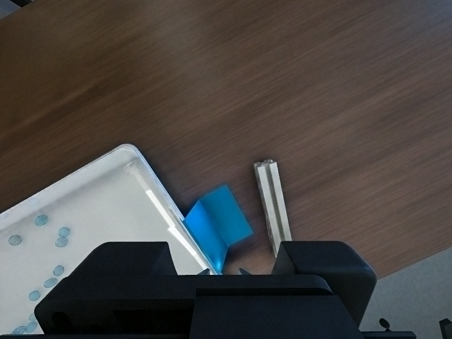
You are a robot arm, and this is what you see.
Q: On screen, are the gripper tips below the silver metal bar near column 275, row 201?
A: Yes
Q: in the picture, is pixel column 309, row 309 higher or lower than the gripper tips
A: Lower
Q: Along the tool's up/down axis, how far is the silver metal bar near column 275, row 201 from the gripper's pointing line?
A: Up: 3.8 centimetres
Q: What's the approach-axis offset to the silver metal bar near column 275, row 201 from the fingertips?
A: 5.2 centimetres
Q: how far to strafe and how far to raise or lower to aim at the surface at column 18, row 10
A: Left: 16.9 centimetres and up: 20.8 centimetres
